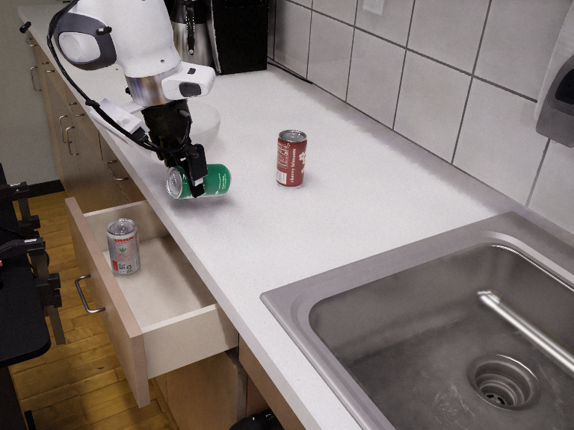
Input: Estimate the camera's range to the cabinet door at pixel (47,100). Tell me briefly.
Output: 2.335m.
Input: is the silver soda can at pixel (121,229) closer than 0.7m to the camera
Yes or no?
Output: no
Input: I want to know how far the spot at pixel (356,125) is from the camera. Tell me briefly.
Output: About 1.387m.
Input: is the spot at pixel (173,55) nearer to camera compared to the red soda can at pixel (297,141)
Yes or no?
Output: yes
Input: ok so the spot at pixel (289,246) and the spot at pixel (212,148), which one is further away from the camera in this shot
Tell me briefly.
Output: That's the spot at pixel (212,148).
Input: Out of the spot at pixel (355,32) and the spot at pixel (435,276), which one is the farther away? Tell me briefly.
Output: The spot at pixel (355,32) is further.
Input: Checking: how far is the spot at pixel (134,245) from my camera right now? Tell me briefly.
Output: Looks like 1.067m.
